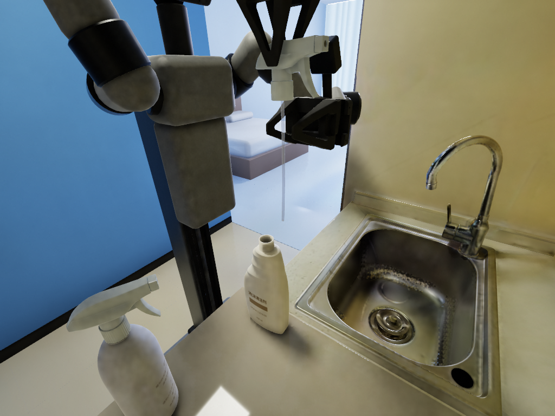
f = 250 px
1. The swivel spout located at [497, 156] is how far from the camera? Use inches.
21.7 inches
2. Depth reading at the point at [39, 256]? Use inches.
50.5 inches
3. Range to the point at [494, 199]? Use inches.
28.1 inches
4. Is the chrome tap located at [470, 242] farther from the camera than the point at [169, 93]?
Yep
